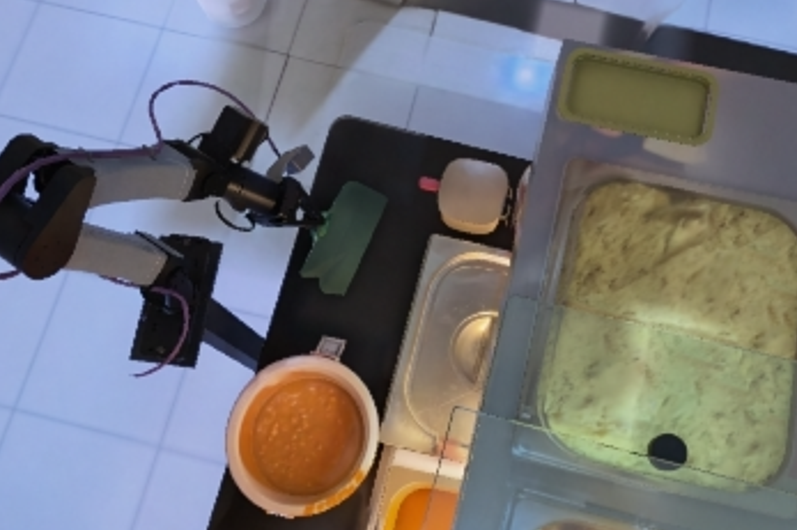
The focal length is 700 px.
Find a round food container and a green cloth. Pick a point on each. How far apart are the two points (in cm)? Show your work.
Round food container: pixel (297, 421), depth ≈ 105.9 cm
Green cloth: pixel (361, 209), depth ≈ 115.9 cm
Difference across the image ≈ 34.3 cm
Depth difference = 115.9 - 105.9 = 10.0 cm
Distance = √(difference across the image² + depth difference²) = √(34.3² + 10.0²) = 35.7 cm
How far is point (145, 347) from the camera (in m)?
1.07
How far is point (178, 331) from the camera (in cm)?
108.0
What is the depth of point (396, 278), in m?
1.14
